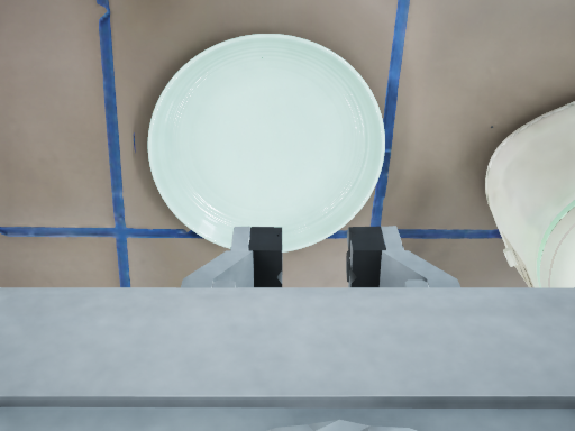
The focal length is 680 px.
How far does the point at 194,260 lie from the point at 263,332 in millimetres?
516

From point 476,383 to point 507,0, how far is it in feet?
1.61

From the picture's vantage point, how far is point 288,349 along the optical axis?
138 millimetres

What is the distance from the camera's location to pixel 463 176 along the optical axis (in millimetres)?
627

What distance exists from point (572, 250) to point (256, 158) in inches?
10.56

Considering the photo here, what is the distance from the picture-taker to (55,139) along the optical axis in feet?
1.92

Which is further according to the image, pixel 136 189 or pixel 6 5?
pixel 136 189

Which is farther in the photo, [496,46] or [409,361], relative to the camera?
[496,46]

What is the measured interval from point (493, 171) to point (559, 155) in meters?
0.07

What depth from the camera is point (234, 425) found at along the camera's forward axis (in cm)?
12.3

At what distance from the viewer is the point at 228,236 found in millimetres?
618

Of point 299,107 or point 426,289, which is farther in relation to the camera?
point 299,107

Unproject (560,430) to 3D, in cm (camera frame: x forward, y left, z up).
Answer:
(12.2, -4.9, -3.8)

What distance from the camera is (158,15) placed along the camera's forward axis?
541 millimetres

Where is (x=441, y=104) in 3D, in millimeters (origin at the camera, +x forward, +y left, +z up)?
(592, -134, 96)

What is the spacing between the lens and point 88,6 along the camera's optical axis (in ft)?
1.75

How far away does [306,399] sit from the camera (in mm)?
127

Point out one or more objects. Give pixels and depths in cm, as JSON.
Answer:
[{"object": "pale green plate", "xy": [266, 116], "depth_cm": 57.9}]
